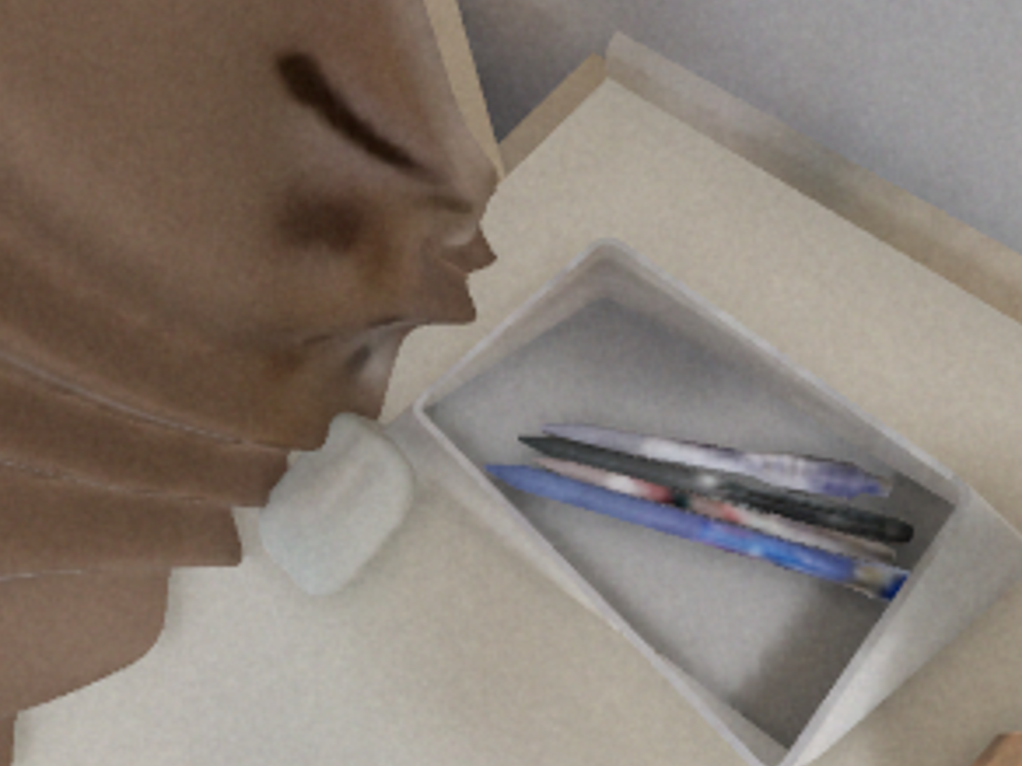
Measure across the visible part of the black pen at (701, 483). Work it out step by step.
Physical size ≈ 15.3 cm
Opposite edges: (518, 437), (912, 536)
Size in the image = sqrt((912 - 518)^2 + (536 - 437)^2) = 406 px
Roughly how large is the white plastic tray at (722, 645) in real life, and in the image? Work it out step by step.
Physical size ≈ 19.2 cm
Opposite edges: (504, 320), (913, 671)
Size in the image = sqrt((913 - 504)^2 + (671 - 320)^2) = 539 px
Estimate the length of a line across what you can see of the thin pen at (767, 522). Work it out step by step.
Physical size ≈ 14.2 cm
Opposite edges: (532, 458), (895, 558)
Size in the image = sqrt((895 - 532)^2 + (558 - 458)^2) = 377 px
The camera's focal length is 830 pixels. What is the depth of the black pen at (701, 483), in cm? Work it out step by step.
Distance = focal length * physical size / size in the image = 830 * 15.3 / 406 = 31.3 cm
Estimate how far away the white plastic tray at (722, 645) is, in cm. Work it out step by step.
Distance = focal length * physical size / size in the image = 830 * 19.2 / 539 = 29.6 cm
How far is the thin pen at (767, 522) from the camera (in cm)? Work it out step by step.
Distance = focal length * physical size / size in the image = 830 * 14.2 / 377 = 31.3 cm
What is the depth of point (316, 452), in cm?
34.1
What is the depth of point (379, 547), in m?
0.351
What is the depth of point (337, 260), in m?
0.275
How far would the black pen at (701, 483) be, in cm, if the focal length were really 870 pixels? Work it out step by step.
Distance = focal length * physical size / size in the image = 870 * 15.3 / 406 = 32.8 cm
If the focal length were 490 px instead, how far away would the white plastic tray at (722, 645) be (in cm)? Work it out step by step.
Distance = focal length * physical size / size in the image = 490 * 19.2 / 539 = 17.5 cm
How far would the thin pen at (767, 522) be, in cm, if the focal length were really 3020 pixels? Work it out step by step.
Distance = focal length * physical size / size in the image = 3020 * 14.2 / 377 = 113.8 cm
